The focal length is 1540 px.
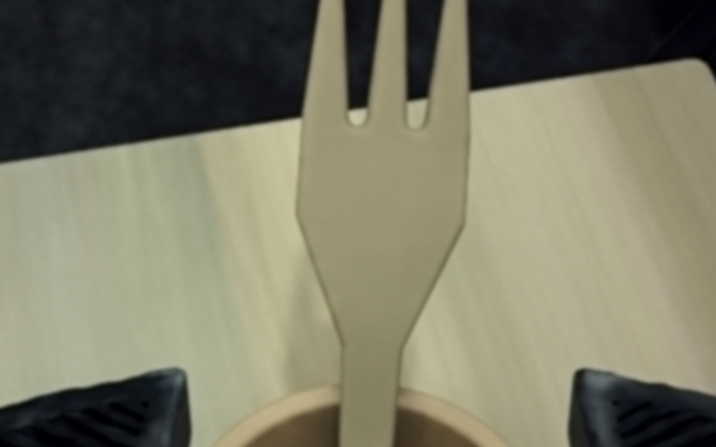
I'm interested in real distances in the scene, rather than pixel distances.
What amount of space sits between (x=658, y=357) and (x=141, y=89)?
1.283 m

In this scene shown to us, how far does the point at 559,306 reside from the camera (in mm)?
328

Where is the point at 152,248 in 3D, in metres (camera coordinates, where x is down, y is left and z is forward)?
(0.005, 0.045, 0.336)

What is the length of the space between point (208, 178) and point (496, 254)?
2.66 inches

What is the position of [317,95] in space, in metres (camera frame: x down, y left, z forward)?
(-0.019, 0.006, 0.231)

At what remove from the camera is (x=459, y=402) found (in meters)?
0.311

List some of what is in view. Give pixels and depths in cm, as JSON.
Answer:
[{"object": "beige fork", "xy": [370, 252], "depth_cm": 23.5}]

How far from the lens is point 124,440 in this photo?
187 mm

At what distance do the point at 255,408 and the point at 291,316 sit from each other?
0.024m

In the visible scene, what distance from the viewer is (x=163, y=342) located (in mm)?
319

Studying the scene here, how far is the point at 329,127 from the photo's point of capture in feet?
0.761

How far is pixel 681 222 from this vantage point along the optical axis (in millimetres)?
343

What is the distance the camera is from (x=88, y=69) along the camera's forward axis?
5.177 feet

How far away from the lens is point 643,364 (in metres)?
0.318

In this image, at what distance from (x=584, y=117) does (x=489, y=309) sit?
0.062 m
